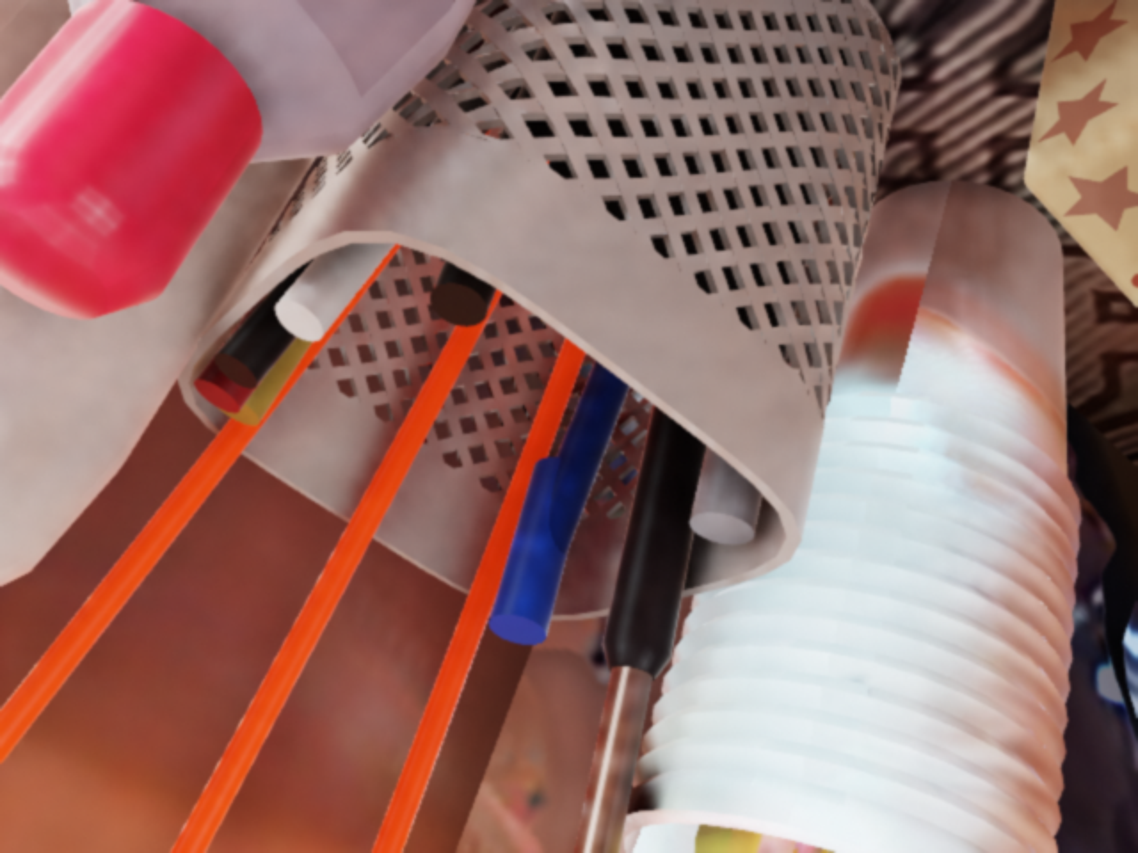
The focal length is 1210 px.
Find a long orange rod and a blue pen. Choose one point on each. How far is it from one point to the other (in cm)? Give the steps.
Long orange rod: at (70, 647), depth ≈ 20.0 cm
Blue pen: at (596, 413), depth ≈ 24.4 cm
Gap in the image plane ≈ 9.6 cm
Depth gap = 24.4 − 20.0 = 4.4 cm
Straight-line distance = √(gap in the image plane² + depth gap²) = √(9.6² + 4.4²) = 10.6 cm
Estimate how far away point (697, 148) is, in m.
0.19
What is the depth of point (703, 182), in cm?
18.9
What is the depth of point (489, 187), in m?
0.17
